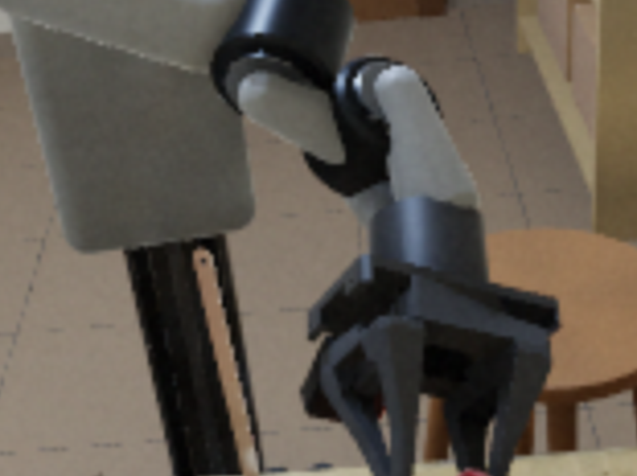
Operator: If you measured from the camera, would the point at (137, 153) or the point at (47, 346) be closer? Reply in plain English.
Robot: The point at (137, 153) is nearer the lens.
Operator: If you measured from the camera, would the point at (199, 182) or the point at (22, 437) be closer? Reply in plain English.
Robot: The point at (199, 182) is nearer the lens.
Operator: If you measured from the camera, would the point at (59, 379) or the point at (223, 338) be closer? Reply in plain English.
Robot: The point at (223, 338) is nearer the lens.
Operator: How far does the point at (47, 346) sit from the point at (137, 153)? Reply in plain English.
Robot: About 1.31 m apart.
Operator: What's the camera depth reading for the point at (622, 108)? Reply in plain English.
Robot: Around 2.18 m.
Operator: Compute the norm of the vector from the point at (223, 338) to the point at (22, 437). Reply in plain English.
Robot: Around 1.60 m.
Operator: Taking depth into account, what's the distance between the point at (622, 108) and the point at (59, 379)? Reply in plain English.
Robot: I get 1.11 m.
